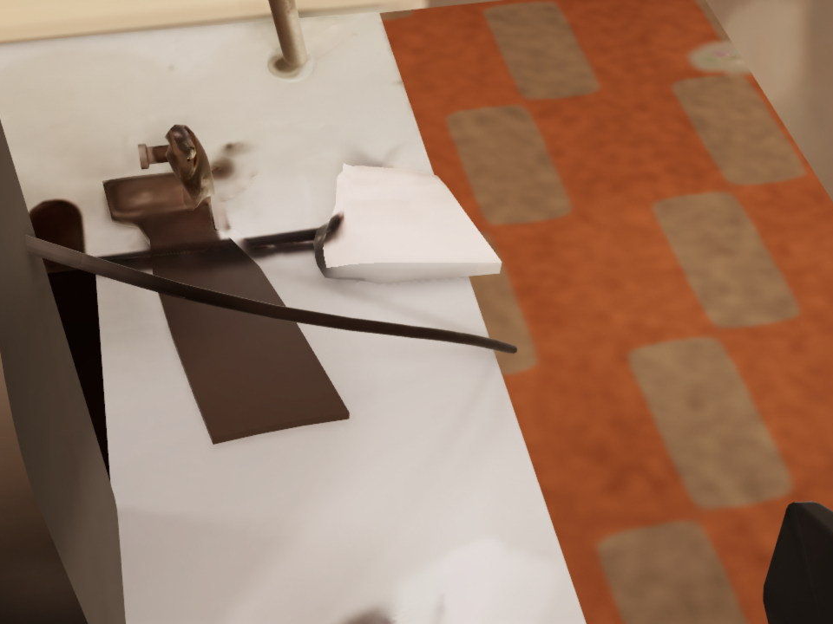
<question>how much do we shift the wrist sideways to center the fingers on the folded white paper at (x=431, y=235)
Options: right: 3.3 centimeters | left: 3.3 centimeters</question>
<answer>right: 3.3 centimeters</answer>
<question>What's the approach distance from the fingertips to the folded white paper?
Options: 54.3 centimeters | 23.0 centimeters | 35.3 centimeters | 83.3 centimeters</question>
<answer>35.3 centimeters</answer>
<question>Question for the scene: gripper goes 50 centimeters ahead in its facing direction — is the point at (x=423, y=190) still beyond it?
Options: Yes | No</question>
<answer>No</answer>
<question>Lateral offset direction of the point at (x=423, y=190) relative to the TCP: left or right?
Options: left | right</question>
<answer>right</answer>
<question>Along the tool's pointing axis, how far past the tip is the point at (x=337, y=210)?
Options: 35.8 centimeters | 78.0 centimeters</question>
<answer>35.8 centimeters</answer>
